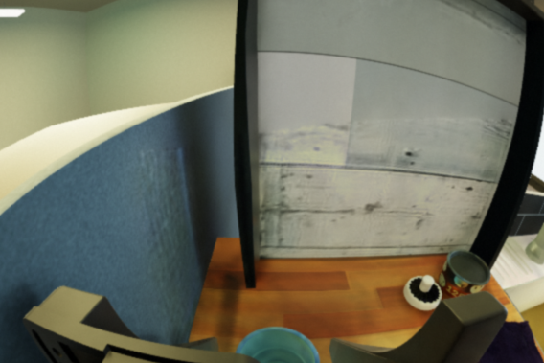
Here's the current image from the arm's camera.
The side of the gripper that the patterned round tin seen at 466,270 is on is the right.
The side of the gripper that the point at 452,79 is on is the right.
The side of the gripper that the point at 422,30 is on is the right.
The side of the gripper that the point at 298,225 is on is the right.
In the eye-in-hand camera, the up/down gap between the gripper's aim and the point at 298,225 is 0.023 m up.
The distance between the lens and the patterned round tin seen at 466,270 is 0.237 m.
From the wrist cam's viewpoint, getting the tool on the point at 422,30 means going up.
